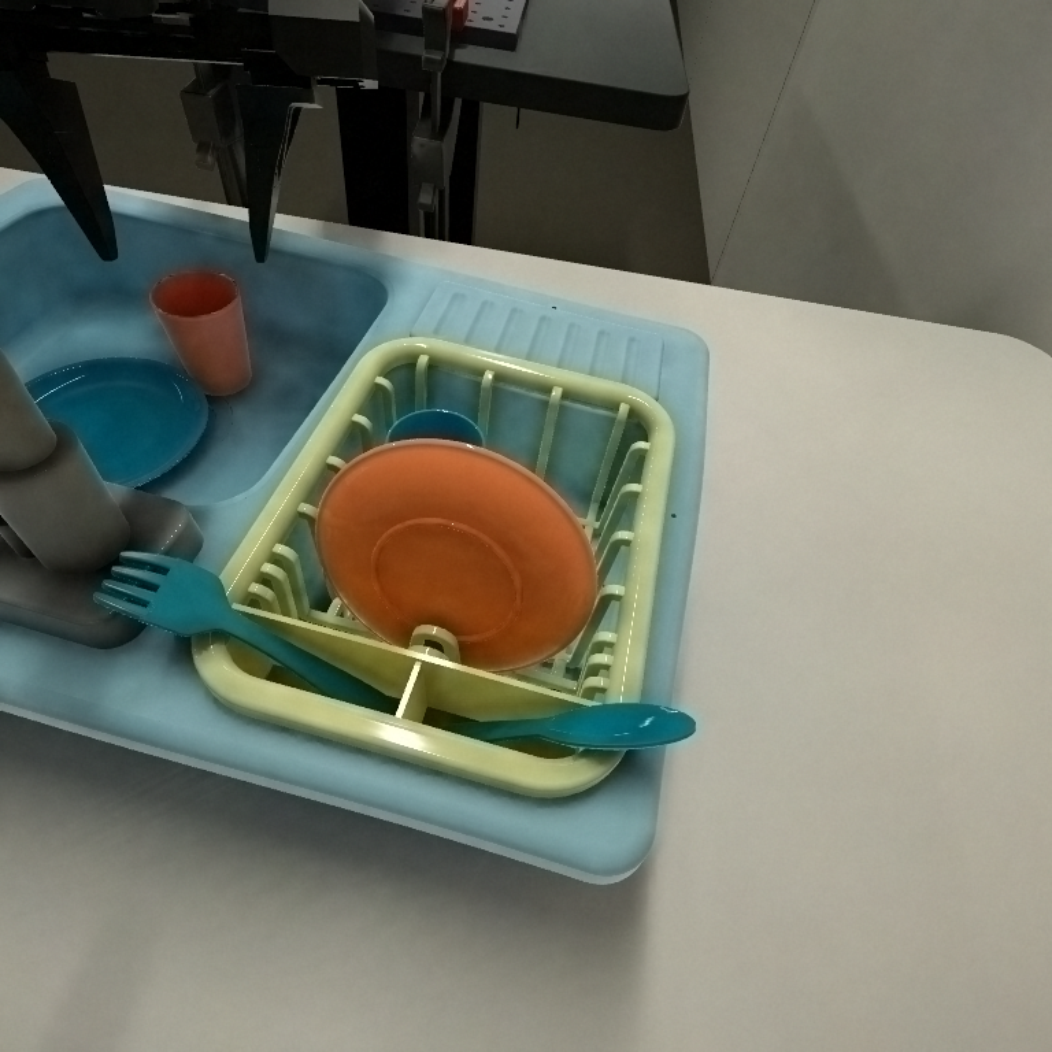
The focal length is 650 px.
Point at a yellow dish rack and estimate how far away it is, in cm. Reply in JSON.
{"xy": [232, 678], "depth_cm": 18.8}
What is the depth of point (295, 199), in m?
1.83
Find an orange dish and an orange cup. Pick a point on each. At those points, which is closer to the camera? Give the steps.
Orange dish: pixel (507, 606), depth: about 21.7 cm
Orange cup: pixel (211, 308), depth: about 34.5 cm
Compare the depths: 21.7 < 34.5
Answer: orange dish
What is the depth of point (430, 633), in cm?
22.1
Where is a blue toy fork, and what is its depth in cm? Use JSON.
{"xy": [185, 611], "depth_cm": 19.0}
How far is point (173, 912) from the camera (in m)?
0.24
